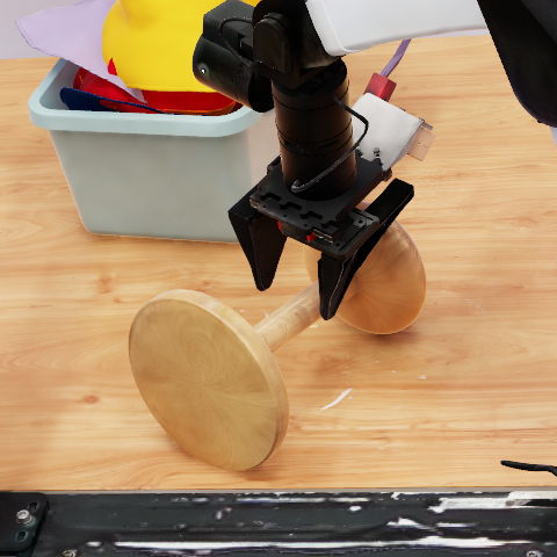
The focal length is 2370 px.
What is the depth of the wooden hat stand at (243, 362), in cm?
182.2
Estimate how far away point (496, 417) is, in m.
1.862
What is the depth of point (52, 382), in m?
1.991
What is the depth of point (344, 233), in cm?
181.8
